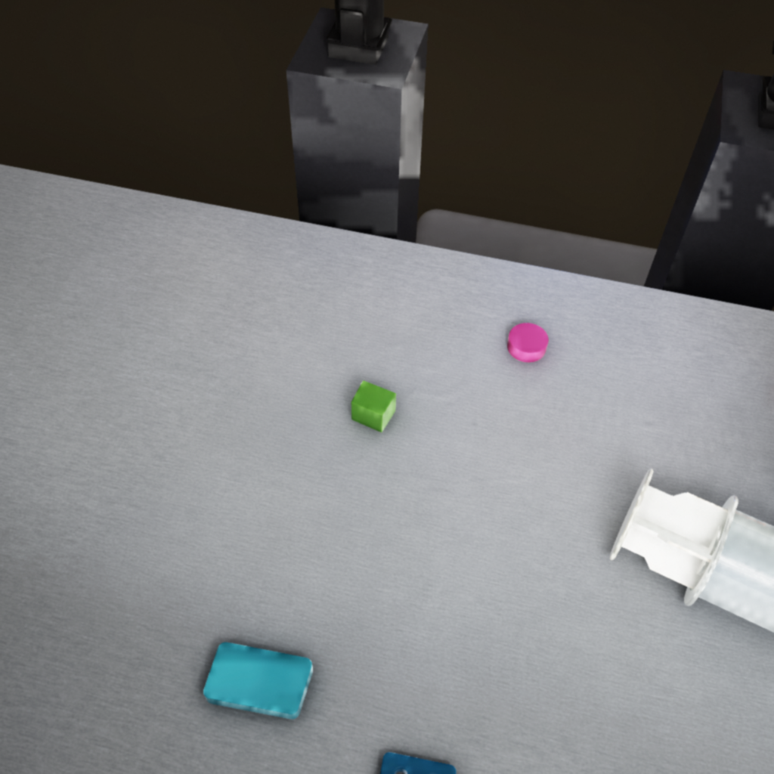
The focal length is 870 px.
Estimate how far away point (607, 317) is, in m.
0.801
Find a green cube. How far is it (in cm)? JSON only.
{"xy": [376, 401], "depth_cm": 70.9}
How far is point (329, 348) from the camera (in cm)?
77.4
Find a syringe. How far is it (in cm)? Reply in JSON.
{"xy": [684, 547], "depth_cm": 59.8}
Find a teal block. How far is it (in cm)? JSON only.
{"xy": [266, 669], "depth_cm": 59.1}
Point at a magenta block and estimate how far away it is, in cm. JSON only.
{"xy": [521, 341], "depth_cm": 76.4}
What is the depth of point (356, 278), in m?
0.825
